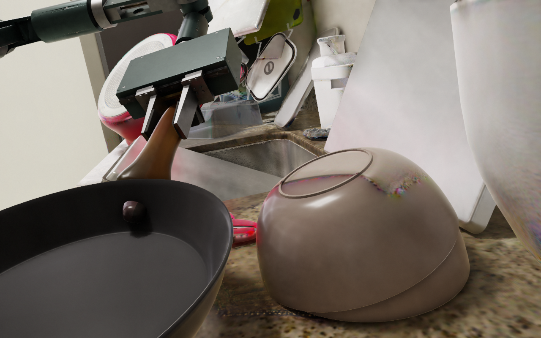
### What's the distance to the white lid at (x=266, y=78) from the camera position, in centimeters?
105.3

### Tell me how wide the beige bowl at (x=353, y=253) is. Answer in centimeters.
12.9

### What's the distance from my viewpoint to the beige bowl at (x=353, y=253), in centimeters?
22.6

